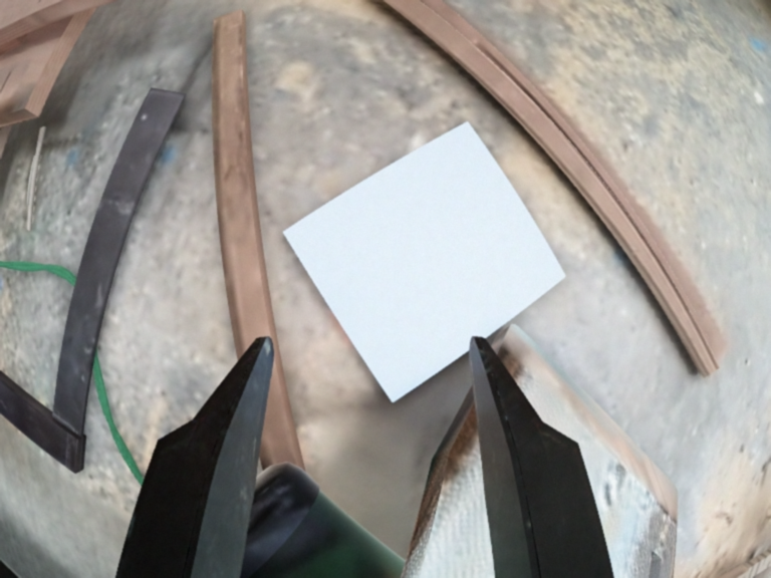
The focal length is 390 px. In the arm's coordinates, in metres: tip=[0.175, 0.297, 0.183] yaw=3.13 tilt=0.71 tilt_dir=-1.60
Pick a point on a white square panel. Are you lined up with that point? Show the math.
White square panel: at (449, 284)
Where the gripper would land if lowered straight down: (374, 320)
Error right in the picture ~ 0.043 m
Error up in the picture ~ 0.020 m
Picture right, in the arm's axes = (cos(yaw), sin(yaw)) = (cos(3.13), sin(3.13)) = (-1.000, 0.012)
Picture up, in the arm's axes = (-sin(yaw), cos(yaw)) = (-0.012, -1.000)
Move = error right * picture right + error up * picture up = 0.043 * (-1.000, 0.012) + 0.020 * (-0.012, -1.000) = (-0.043, -0.019) m
New position = tip + move = (0.175, 0.297) + (-0.043, -0.019) = (0.132, 0.278) m
Distance to move = sqrt((-0.043)**2 + (-0.019)**2) = 0.047 m
Lined up (within 0.02 m)? 0.047 >= 0.02, so no
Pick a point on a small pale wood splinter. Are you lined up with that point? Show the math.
Small pale wood splinter: at (33, 170)
Where the gripper would land if lowered straight down: (374, 320)
Error right in the picture ~ -0.301 m
Error up in the picture ~ 0.122 m
Picture right, in the arm's axes = (cos(yaw), sin(yaw)) = (cos(3.13), sin(3.13)) = (-1.000, 0.012)
Picture up, in the arm's axes = (-sin(yaw), cos(yaw)) = (-0.012, -1.000)
Move = error right * picture right + error up * picture up = -0.301 * (-1.000, 0.012) + 0.122 * (-0.012, -1.000) = (0.300, -0.126) m
New position = tip + move = (0.175, 0.297) + (0.300, -0.126) = (0.475, 0.171) m
Distance to move = sqrt(0.300**2 + (-0.126)**2) = 0.325 m
Lined up (within 0.02 m)? 0.325 >= 0.02, so no
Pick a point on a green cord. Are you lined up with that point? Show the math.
Green cord: at (136, 472)
Where the gripper would land if lowered straight down: (374, 320)
Error right in the picture ~ -0.177 m
Error up in the picture ~ -0.117 m
Picture right, in the arm's axes = (cos(yaw), sin(yaw)) = (cos(3.13), sin(3.13)) = (-1.000, 0.012)
Picture up, in the arm's axes = (-sin(yaw), cos(yaw)) = (-0.012, -1.000)
Move = error right * picture right + error up * picture up = -0.177 * (-1.000, 0.012) + (-0.117) * (-0.012, -1.000) = (0.178, 0.115) m
New position = tip + move = (0.175, 0.297) + (0.178, 0.115) = (0.353, 0.412) m
Distance to move = sqrt(0.178**2 + 0.115**2) = 0.212 m
Lined up (within 0.02 m)? 0.212 >= 0.02, so no
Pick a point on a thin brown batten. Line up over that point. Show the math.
Thin brown batten: at (239, 180)
Where the gripper would land if lowered straight down: (374, 320)
Error right in the picture ~ -0.087 m
Error up in the picture ~ 0.087 m
Picture right, in the arm's axes = (cos(yaw), sin(yaw)) = (cos(3.13), sin(3.13)) = (-1.000, 0.012)
Picture up, in the arm's axes = (-sin(yaw), cos(yaw)) = (-0.012, -1.000)
Move = error right * picture right + error up * picture up = -0.087 * (-1.000, 0.012) + 0.087 * (-0.012, -1.000) = (0.086, -0.088) m
New position = tip + move = (0.175, 0.297) + (0.086, -0.088) = (0.261, 0.209) m
Distance to move = sqrt(0.086**2 + (-0.088)**2) = 0.123 m
Lined up before moving (within 0.02 m)? 0.123 >= 0.02, so no
